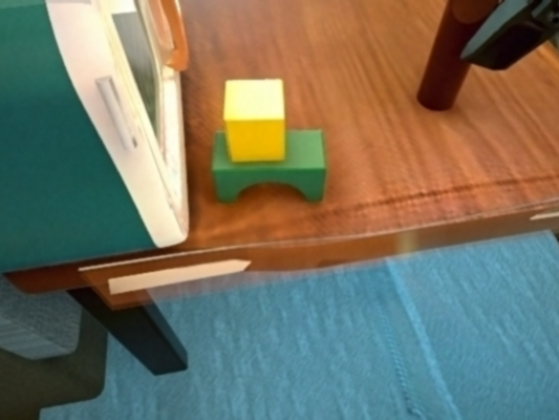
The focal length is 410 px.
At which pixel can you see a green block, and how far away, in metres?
(310, 149), 0.223 metres

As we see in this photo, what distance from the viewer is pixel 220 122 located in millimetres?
279

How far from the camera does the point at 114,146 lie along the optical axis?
136mm

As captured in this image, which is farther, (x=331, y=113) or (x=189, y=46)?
(x=189, y=46)

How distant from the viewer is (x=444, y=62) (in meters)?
0.25

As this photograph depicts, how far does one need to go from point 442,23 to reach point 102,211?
216mm

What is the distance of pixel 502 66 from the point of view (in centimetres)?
21.9

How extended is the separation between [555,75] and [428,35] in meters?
0.10

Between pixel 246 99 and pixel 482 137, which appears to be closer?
pixel 246 99

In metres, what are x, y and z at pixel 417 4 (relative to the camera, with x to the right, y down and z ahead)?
(0.123, -0.182, 0.363)

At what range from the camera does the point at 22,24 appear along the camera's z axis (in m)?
0.10

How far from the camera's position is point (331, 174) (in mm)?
252

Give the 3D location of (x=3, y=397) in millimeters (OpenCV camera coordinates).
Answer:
(-244, 166, 365)

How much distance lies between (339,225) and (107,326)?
0.20 meters

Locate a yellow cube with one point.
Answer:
(257, 138)

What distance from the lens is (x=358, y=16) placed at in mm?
353

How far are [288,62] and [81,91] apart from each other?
225 mm

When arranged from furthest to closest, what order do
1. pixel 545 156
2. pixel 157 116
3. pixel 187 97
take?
pixel 187 97 → pixel 545 156 → pixel 157 116

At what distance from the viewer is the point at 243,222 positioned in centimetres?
23.2
